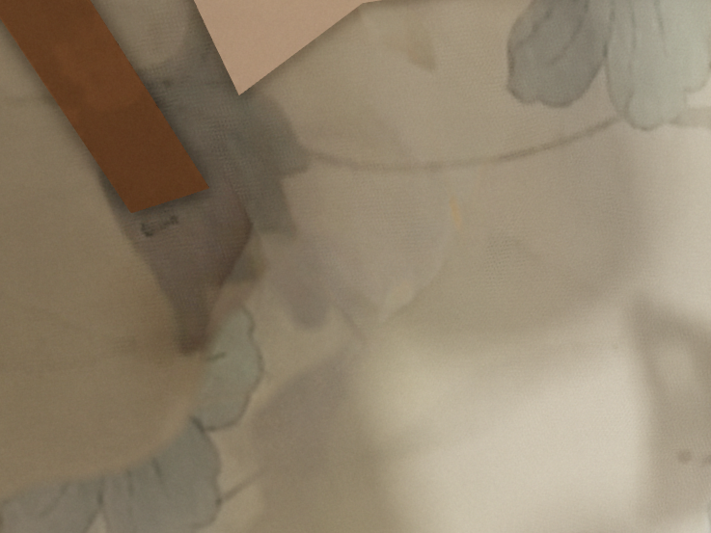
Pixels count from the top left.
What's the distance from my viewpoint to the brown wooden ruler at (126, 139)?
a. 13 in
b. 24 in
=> a.
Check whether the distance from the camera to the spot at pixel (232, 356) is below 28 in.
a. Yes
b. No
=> a.
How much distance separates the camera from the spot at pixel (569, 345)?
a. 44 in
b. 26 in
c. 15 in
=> c.
